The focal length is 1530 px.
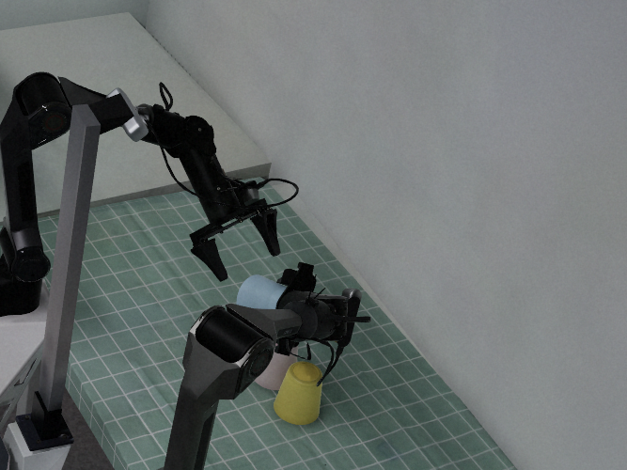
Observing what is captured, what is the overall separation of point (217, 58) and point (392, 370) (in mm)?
899

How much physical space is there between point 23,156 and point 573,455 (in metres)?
0.96

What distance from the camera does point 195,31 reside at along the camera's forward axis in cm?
328.1

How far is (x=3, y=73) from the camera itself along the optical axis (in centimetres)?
314.3

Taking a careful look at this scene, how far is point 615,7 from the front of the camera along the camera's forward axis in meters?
2.12

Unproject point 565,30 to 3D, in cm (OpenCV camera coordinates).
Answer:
(36.6, -29.7, 222.5)

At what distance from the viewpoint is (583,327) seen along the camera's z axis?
7.523ft

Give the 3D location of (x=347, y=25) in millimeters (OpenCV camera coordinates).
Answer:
(61, -374, 2745)

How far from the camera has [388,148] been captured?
268.8 cm

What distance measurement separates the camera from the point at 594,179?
2.22 m

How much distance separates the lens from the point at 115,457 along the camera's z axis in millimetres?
2383

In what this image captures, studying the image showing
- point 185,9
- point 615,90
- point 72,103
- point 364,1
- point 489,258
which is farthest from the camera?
point 185,9

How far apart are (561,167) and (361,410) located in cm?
55.3

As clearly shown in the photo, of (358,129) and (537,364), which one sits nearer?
(537,364)

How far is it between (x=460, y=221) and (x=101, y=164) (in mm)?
787

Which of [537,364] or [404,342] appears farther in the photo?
[404,342]

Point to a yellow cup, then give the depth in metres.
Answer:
(303, 394), 2.451 metres

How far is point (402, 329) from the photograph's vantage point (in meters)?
2.73
